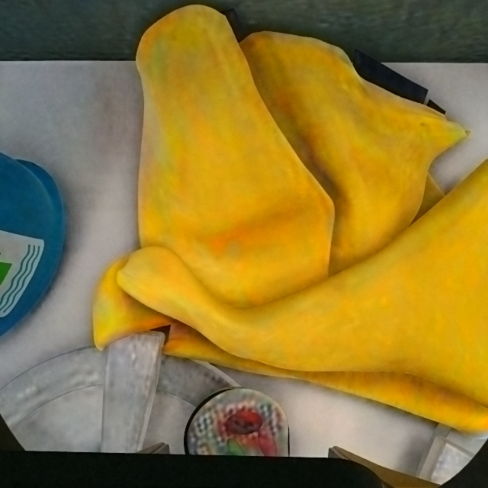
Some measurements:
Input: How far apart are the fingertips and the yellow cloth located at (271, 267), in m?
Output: 0.058
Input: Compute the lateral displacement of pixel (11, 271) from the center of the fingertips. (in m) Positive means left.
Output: 0.070
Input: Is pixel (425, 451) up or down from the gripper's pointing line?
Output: down
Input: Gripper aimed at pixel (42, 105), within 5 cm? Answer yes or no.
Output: no
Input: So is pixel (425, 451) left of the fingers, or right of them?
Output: right
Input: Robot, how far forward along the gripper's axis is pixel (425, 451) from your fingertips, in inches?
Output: 1.0
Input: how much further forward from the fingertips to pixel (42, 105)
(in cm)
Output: 9.4
